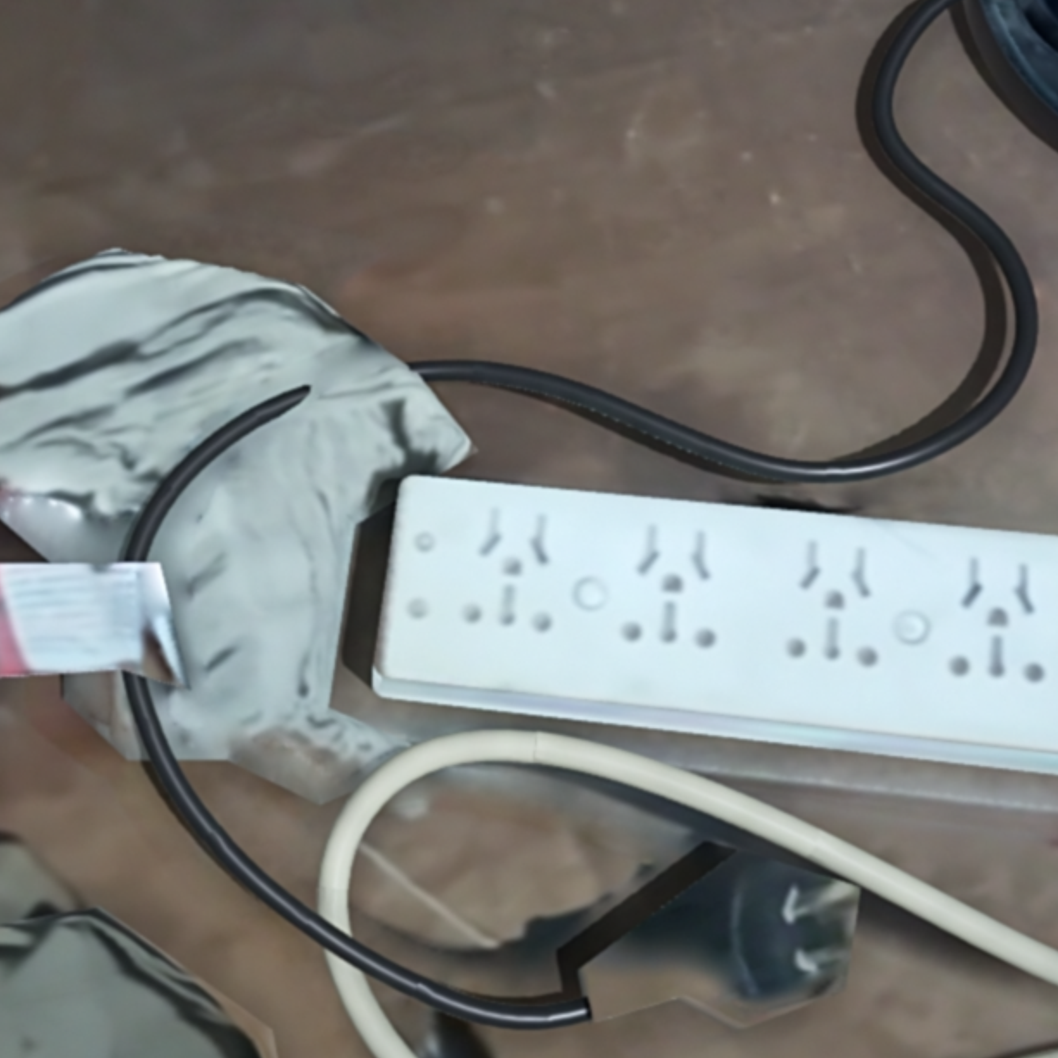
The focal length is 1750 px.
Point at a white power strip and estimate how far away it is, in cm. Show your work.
Location: (875, 680)
Opposite edges: (762, 740), (788, 511)
Apparent size = √((788 − 762)² + (740 − 511)²) = 230 px
Physical size ≈ 6.4 cm
Depth = focal length × physical size / apparent size = 1750 × 6.4 / 230 = 48.7 cm
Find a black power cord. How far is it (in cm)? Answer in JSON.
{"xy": [768, 925], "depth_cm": 46.5}
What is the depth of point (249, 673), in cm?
49.6
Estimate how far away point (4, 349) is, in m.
0.527
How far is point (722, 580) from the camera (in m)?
0.481
